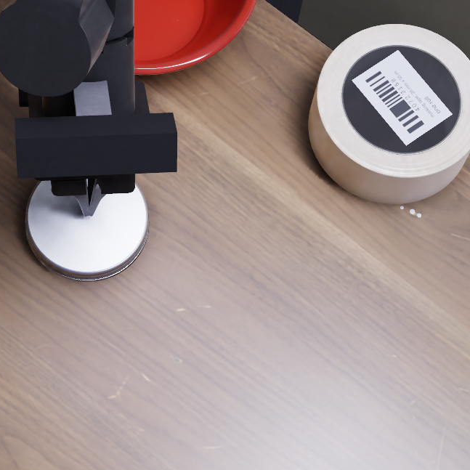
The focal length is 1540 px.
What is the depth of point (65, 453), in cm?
100.6
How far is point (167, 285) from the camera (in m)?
1.048
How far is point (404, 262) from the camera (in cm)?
106.2
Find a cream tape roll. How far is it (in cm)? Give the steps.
Position in the image: (371, 123)
Endpoints: (389, 24), (389, 204)
Apparent size = 204 − 24 = 180 px
True size ≈ 12.5 cm
Distance = focal length × true size / apparent size = 1540 × 12.5 / 180 = 106.9 cm
